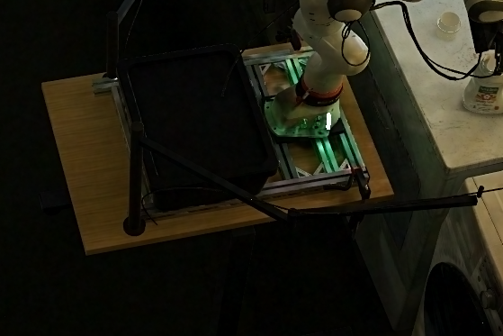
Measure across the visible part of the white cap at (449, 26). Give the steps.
Real size ~ 8.5 cm
Edges: (449, 11), (449, 40)
Size in pixels = 40 - 11 = 29 px
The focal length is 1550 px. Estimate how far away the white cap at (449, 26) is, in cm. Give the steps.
Distance from the camera = focal length * real size / size in pixels = 1550 * 8.5 / 29 = 454.3 cm
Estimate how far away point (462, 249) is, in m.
4.28
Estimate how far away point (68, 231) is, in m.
5.32
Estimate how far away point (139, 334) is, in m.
5.10
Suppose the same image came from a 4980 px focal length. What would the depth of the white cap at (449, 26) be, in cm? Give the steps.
Distance from the camera = focal length * real size / size in pixels = 4980 * 8.5 / 29 = 1459.7 cm
